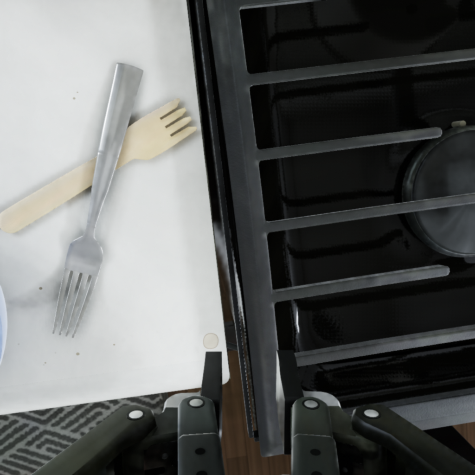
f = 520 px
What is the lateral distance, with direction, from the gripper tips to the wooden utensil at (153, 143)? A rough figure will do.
3 inches to the left
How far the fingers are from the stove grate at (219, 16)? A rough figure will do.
10 inches
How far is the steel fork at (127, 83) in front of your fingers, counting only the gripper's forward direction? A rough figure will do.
7 inches
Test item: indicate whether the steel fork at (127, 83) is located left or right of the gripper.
Left
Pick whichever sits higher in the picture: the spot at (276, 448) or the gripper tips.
The gripper tips
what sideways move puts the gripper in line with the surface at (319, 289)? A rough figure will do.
2 inches to the right
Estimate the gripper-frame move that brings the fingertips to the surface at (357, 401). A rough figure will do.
4 inches to the right / 5 inches down / 8 inches forward
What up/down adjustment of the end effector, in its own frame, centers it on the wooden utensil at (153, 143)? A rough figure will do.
3 inches up
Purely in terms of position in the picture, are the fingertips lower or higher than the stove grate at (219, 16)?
Lower
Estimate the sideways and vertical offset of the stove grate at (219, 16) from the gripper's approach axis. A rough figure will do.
1 inch to the left / 7 inches up
